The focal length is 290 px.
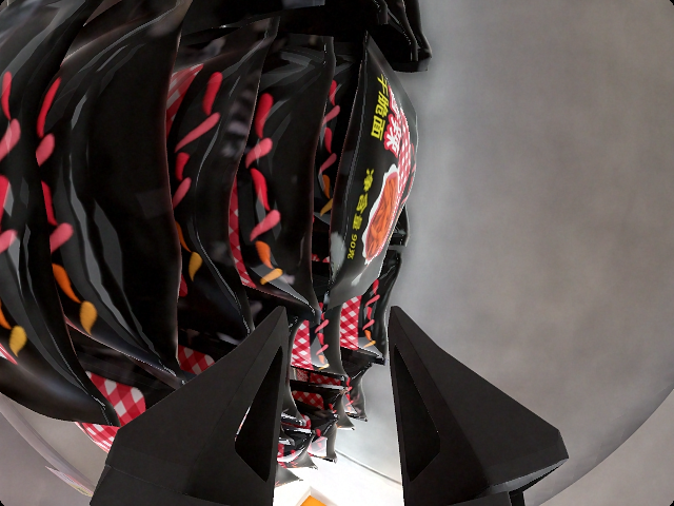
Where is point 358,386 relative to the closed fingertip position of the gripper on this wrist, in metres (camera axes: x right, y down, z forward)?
(0.027, 0.146, 0.234)

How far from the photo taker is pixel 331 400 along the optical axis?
0.314 m

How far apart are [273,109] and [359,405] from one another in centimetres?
37.3

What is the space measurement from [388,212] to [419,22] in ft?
0.516

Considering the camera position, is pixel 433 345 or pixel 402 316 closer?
pixel 433 345

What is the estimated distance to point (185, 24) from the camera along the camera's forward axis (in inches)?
4.26

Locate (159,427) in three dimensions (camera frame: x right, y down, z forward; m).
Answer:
(-0.033, 0.032, 0.040)

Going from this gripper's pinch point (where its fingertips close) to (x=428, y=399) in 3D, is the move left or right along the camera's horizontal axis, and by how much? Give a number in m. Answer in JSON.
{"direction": "right", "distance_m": 0.021}

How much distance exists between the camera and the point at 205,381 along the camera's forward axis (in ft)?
0.185

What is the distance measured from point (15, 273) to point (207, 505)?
0.079 meters

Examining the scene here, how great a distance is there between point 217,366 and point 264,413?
0.111 ft

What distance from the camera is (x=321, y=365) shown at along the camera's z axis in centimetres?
24.1

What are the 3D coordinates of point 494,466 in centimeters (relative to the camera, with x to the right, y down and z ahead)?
(2.5, 3.4, 3.2)

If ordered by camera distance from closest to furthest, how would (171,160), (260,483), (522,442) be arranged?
(522,442)
(260,483)
(171,160)

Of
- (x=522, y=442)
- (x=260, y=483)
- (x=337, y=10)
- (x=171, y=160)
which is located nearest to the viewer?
(x=522, y=442)

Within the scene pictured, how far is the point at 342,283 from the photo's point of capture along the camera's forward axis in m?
0.135

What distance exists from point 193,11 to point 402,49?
0.131 meters

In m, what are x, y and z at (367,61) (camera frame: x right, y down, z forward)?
(0.015, -0.097, 0.124)

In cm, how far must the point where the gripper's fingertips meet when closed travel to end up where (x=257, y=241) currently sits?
5.3

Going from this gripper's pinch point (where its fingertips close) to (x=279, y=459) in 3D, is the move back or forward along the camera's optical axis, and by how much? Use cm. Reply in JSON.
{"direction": "forward", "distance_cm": 14.5}

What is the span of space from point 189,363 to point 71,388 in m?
0.088

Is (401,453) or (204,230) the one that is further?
(204,230)

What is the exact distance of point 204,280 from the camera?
0.114 metres

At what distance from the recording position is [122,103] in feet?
0.172

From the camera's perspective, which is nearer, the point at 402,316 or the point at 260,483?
the point at 260,483

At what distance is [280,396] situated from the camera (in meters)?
0.092

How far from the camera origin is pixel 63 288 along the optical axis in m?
0.060
